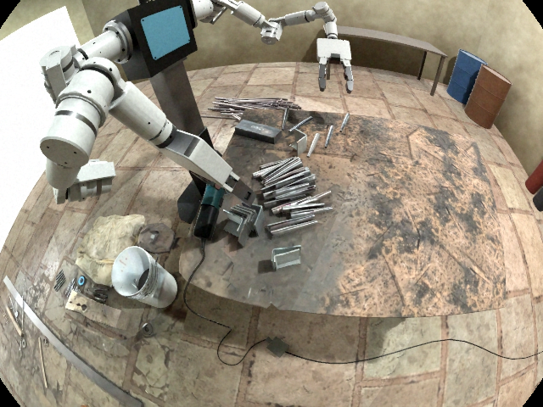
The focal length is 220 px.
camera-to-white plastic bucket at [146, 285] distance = 1.014m
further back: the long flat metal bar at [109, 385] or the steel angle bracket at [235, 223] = the long flat metal bar
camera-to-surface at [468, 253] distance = 0.559m
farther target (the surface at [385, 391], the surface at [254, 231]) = the surface at [385, 391]
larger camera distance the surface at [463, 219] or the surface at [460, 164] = the surface at [460, 164]
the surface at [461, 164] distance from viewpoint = 0.794m
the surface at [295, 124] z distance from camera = 1.017m
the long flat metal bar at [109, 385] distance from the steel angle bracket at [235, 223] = 1.625m
